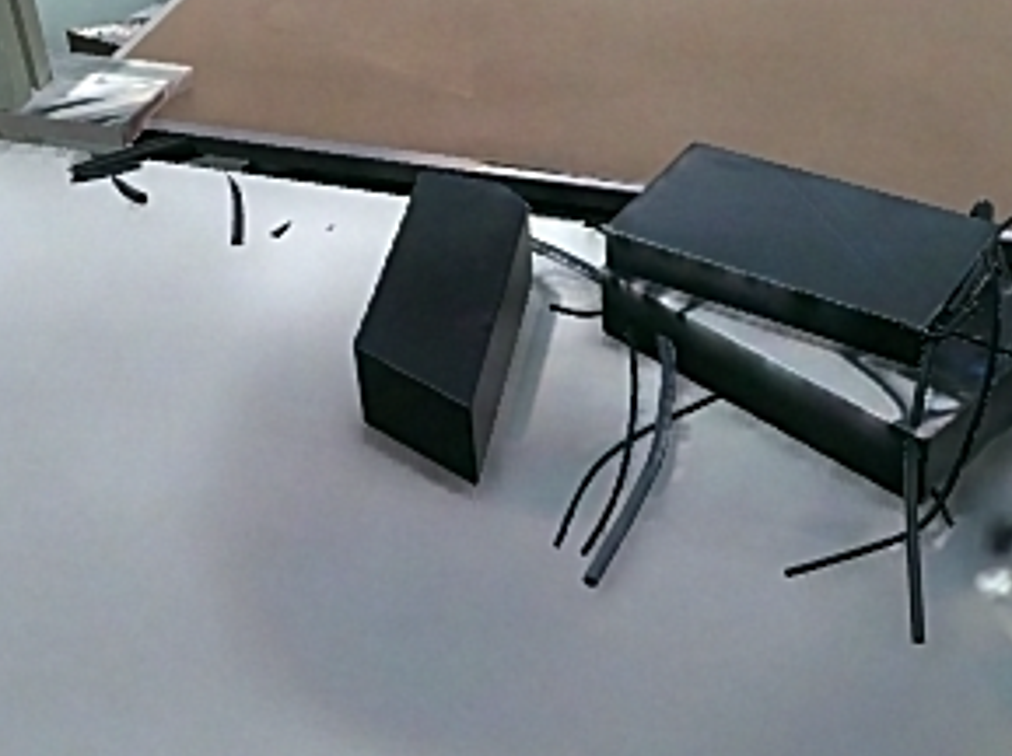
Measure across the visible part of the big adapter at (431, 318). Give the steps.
Physical span: about 7.2 cm
Opposite edges: (367, 301), (517, 342)
Apparent span = sqrt((517 - 367)^2 + (342 - 301)^2) = 156 px
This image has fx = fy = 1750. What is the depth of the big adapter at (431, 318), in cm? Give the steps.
Depth = focal length * physical span / apparent span = 1750 * 7.2 / 156 = 80.8 cm
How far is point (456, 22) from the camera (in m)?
1.06
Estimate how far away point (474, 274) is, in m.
0.79
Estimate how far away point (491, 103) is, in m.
0.98
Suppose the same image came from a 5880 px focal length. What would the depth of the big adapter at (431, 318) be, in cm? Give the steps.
Depth = focal length * physical span / apparent span = 5880 * 7.2 / 156 = 271.4 cm
